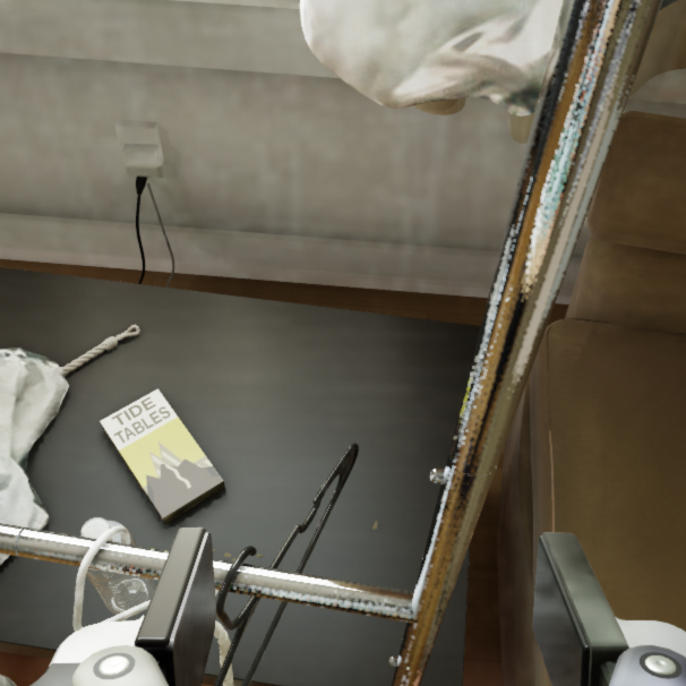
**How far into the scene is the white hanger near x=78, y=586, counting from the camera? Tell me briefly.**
The white hanger near x=78, y=586 sits about 628 millimetres away.

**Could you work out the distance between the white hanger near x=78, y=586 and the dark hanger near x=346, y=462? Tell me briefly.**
~320 millimetres

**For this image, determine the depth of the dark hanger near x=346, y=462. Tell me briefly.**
I'd estimate 871 millimetres.

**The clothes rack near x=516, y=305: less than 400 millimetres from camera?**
Yes

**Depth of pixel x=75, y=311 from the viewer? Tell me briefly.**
Roughly 1289 millimetres.

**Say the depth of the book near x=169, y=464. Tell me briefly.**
1120 millimetres.

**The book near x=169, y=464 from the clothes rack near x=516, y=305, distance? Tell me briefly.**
Estimated: 874 millimetres.

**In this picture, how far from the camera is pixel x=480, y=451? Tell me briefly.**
Somewhere near 402 millimetres.

